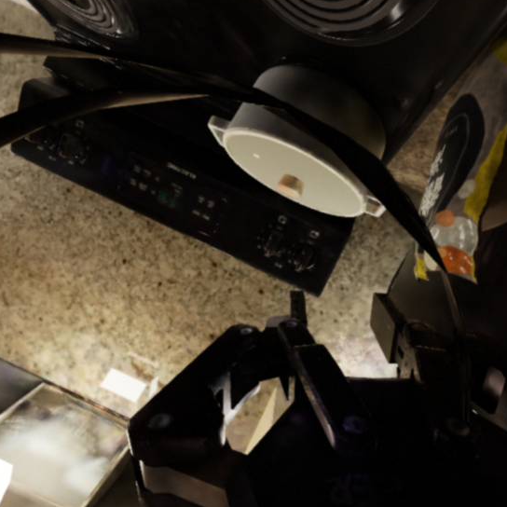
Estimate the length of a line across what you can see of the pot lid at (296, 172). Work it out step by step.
Real size ≈ 23.3 cm
Endpoints: (223, 136), (366, 207)
Apparent size = √((366 − 223)² + (207 − 136)²) = 160 px
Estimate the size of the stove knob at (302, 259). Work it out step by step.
Real size ≈ 5.0 cm
Endpoints: (295, 266), (313, 249)
Apparent size = √((313 − 295)² + (266 − 249)²) = 25 px
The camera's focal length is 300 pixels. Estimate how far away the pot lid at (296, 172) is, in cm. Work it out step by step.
Distance from the camera = focal length × real size ÷ apparent size = 300 × 23.3 ÷ 160 = 43.7 cm
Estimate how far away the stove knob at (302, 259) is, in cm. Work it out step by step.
Distance from the camera = focal length × real size ÷ apparent size = 300 × 5.0 ÷ 25 = 60.0 cm
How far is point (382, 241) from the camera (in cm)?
75.3
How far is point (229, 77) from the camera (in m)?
0.523
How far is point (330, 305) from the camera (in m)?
0.749
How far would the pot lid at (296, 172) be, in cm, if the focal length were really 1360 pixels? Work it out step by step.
Distance from the camera = focal length × real size ÷ apparent size = 1360 × 23.3 ÷ 160 = 198.1 cm
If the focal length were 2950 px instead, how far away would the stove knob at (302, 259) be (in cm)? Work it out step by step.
Distance from the camera = focal length × real size ÷ apparent size = 2950 × 5.0 ÷ 25 = 590.0 cm
